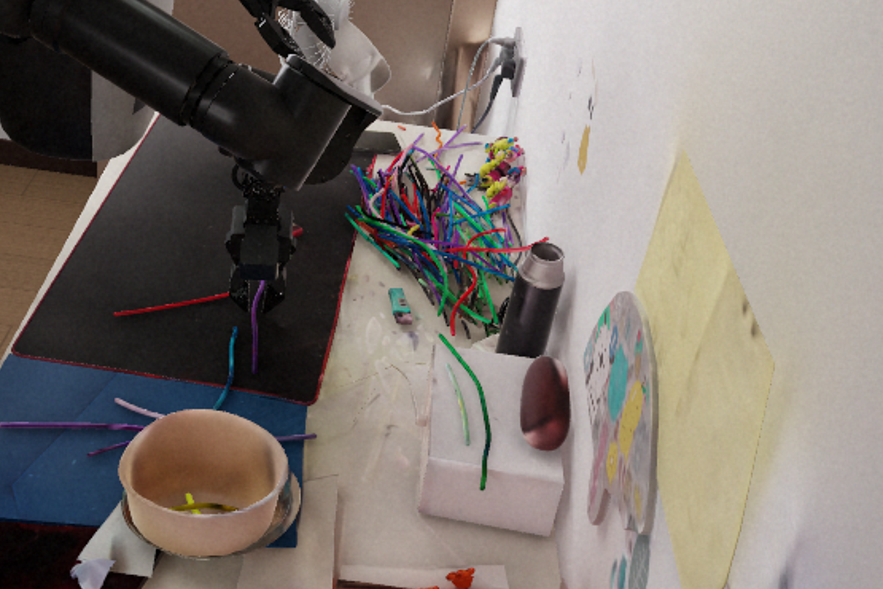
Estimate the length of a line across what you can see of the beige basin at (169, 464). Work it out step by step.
Real span ≈ 17.0 cm
Edge pixels: (123, 453), (274, 510)
Span in the image = √((274 - 123)² + (510 - 453)²) = 161 px
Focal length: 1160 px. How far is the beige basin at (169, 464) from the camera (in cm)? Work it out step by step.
Depth = focal length · real span / span in the image = 1160 · 17.0 / 161 = 122.5 cm
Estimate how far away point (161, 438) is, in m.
1.271
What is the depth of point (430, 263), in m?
1.764
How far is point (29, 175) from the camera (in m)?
3.338
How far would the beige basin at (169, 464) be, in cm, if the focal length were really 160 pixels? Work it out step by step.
Depth = focal length · real span / span in the image = 160 · 17.0 / 161 = 16.9 cm
